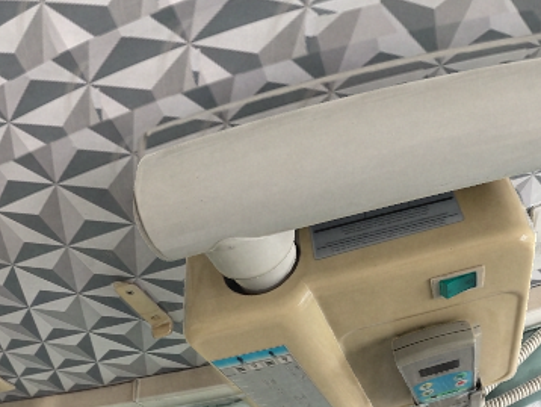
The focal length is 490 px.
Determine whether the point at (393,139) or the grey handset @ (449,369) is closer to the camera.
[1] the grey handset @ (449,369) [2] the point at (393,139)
2
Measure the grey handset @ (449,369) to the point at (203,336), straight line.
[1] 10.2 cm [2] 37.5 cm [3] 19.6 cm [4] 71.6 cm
3
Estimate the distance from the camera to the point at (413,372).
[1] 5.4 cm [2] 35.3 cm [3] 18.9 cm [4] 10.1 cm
2
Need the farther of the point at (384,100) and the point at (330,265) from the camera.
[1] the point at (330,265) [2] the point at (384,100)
1
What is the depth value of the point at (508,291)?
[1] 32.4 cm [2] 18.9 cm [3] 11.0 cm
1
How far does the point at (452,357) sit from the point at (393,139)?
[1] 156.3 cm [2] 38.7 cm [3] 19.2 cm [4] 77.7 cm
3
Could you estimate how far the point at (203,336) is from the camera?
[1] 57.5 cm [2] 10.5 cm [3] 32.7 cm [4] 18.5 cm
3
